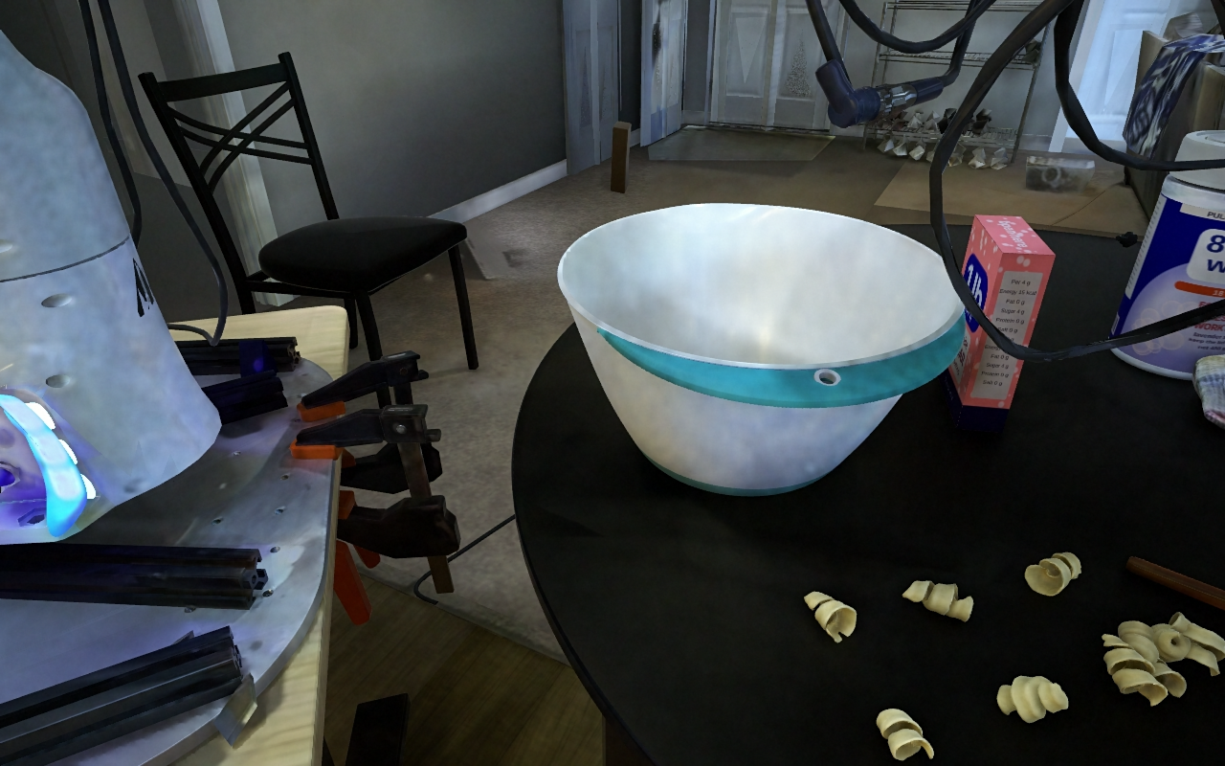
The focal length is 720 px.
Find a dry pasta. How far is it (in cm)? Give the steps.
Pixel: (1040, 574)
Edges: (1029, 586), (1080, 562)
Size in pixels = sqrt((1080 - 1029)**2 + (586 - 562)**2) = 56 px
Real size ~ 3.5 cm
Distance from the camera = focal length * real size / size in pixels = 720 * 3.5 / 56 = 45.0 cm
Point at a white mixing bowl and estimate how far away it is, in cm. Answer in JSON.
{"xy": [737, 406], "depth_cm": 43.4}
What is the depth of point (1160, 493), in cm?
54.4
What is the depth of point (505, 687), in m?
1.293
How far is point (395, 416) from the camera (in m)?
0.549
